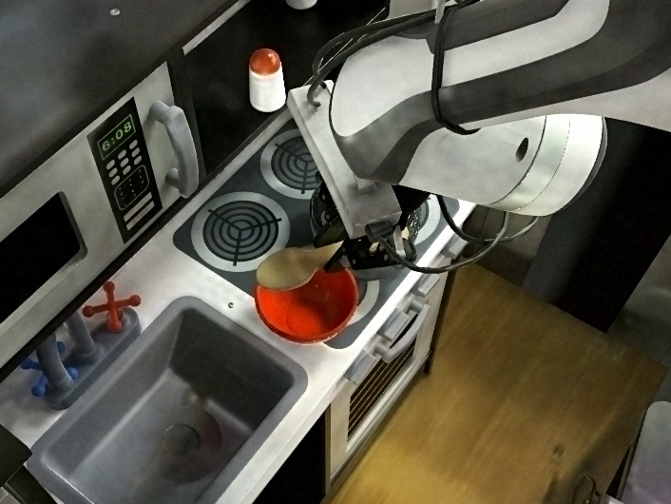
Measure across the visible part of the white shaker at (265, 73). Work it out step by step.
Actual span ≈ 6.2 cm
Opposite edges: (264, 48), (268, 112)
Span in the image = √((268 − 264)² + (112 − 48)²) = 64 px
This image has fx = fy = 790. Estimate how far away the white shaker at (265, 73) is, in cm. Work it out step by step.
Depth = focal length × actual span / span in the image = 790 × 6.2 / 64 = 76.5 cm
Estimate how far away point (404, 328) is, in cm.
108.5
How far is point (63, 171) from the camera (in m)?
0.563
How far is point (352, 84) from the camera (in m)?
0.474
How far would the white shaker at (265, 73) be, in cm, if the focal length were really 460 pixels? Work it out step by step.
Depth = focal length × actual span / span in the image = 460 × 6.2 / 64 = 44.6 cm
